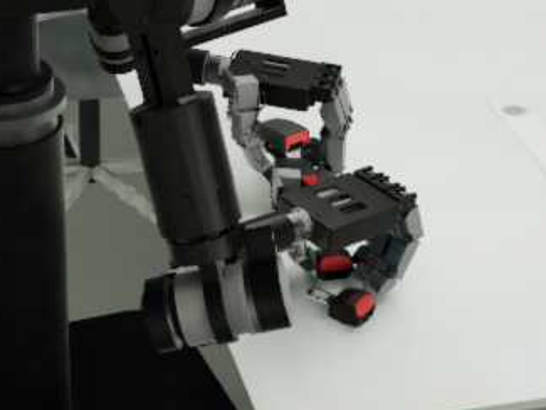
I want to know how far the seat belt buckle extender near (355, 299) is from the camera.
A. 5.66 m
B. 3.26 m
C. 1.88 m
C. 1.88 m
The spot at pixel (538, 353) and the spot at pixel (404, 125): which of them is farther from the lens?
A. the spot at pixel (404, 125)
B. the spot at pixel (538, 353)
A. the spot at pixel (404, 125)
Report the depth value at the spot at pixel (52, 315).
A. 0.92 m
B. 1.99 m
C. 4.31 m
B. 1.99 m
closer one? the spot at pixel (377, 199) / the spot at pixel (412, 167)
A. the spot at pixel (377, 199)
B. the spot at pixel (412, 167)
A. the spot at pixel (377, 199)
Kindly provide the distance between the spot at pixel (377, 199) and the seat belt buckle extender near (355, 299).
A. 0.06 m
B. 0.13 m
B. 0.13 m
